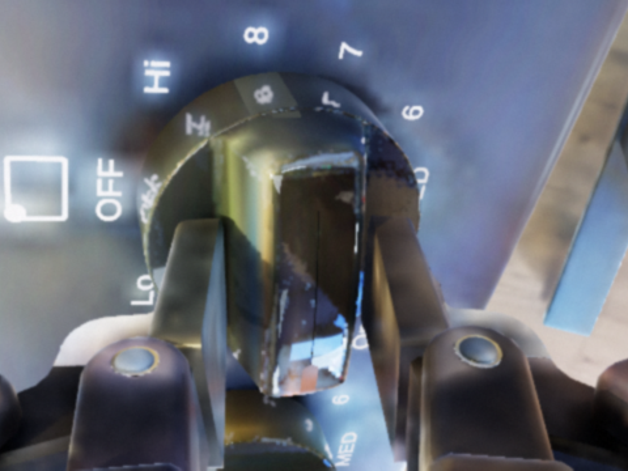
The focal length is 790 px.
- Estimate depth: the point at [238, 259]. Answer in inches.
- Depth: 5.1 inches.
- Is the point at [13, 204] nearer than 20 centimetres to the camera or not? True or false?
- True
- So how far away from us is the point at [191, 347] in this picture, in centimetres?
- That's 9.5 centimetres.
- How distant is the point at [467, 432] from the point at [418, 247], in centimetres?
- I get 4.5 centimetres.
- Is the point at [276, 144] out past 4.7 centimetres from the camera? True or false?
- True
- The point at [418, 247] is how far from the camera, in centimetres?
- It's 12.0 centimetres away.
